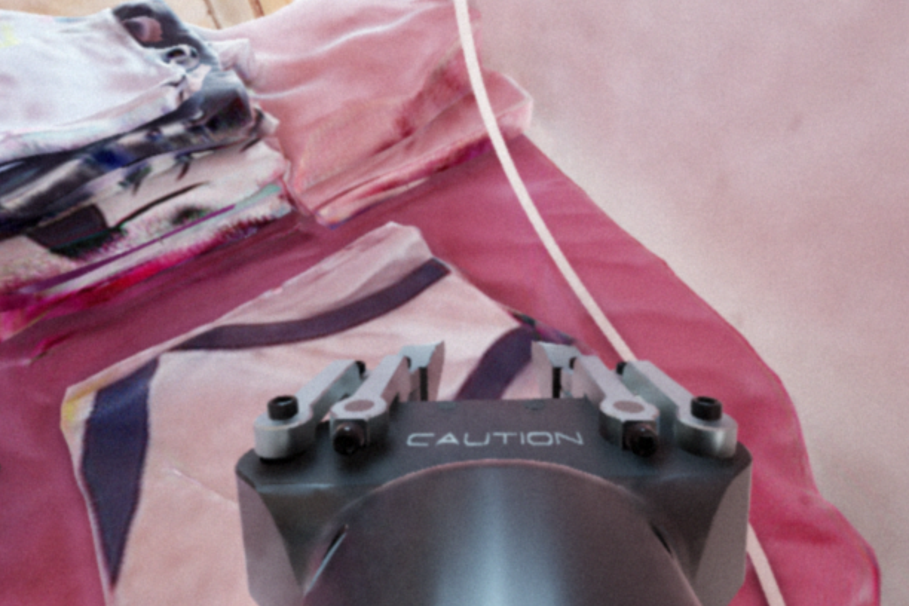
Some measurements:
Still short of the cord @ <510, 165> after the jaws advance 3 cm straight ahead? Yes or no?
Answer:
yes
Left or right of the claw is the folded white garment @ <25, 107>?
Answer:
left
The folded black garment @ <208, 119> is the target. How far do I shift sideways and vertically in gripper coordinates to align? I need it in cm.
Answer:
left by 17 cm / up by 12 cm
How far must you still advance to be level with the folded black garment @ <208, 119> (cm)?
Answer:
8 cm
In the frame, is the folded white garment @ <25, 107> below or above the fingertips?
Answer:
above
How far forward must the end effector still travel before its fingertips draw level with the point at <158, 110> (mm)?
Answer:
69 mm
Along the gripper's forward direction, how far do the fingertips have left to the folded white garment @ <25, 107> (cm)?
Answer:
7 cm
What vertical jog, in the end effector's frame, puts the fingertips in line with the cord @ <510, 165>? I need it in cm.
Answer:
up by 9 cm
